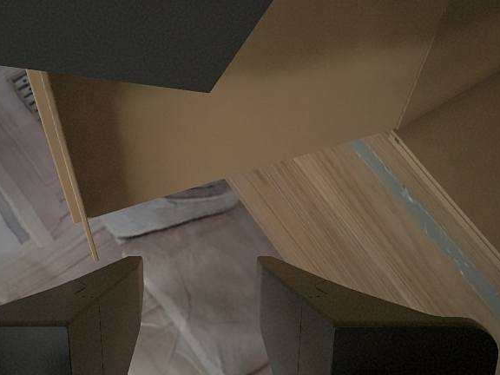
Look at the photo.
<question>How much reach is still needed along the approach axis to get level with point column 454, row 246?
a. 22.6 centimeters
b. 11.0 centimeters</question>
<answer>a</answer>
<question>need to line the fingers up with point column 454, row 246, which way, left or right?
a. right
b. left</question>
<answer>a</answer>
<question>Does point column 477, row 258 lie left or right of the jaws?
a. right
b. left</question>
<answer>a</answer>
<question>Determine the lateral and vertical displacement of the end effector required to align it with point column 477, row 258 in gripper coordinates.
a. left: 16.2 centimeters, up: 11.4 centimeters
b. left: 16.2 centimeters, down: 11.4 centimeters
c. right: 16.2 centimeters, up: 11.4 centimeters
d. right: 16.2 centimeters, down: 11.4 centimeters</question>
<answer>d</answer>
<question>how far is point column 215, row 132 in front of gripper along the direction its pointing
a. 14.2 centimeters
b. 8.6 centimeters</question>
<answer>b</answer>
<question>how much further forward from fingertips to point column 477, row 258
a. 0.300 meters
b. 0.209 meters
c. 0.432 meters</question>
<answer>b</answer>
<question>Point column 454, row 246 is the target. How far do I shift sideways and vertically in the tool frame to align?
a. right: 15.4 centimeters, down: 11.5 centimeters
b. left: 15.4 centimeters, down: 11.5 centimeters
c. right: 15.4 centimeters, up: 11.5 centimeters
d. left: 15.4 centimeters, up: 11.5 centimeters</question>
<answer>a</answer>
